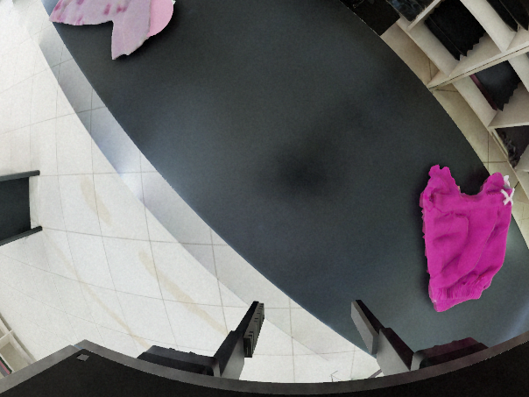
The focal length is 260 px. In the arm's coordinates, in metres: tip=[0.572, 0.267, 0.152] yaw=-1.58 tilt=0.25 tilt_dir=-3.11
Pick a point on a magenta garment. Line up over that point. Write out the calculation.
Magenta garment: at (461, 226)
Going straight down, the gripper lands at: (301, 233)
Gap right in the picture ≈ 0.220 m
Gap up in the picture ≈ 0.004 m
Picture right, in the arm's axes = (cos(yaw), sin(yaw)) = (cos(-1.58), sin(-1.58)) = (-0.009, -1.000)
Picture up, in the arm's axes = (-sin(yaw), cos(yaw)) = (1.000, -0.009)
Move = gap right × picture right + gap up × picture up = 0.220 × (-0.009, -1.000) + 0.004 × (1.000, -0.009) = (0.002, -0.220) m
Goal = tip + move = (0.572, 0.267) + (0.002, -0.220) = (0.574, 0.047) m
Distance to move = √(0.002² + (-0.220)²) = 0.220 m
Already lined up (within 0.02 m)? 0.220 ≥ 0.02, so no
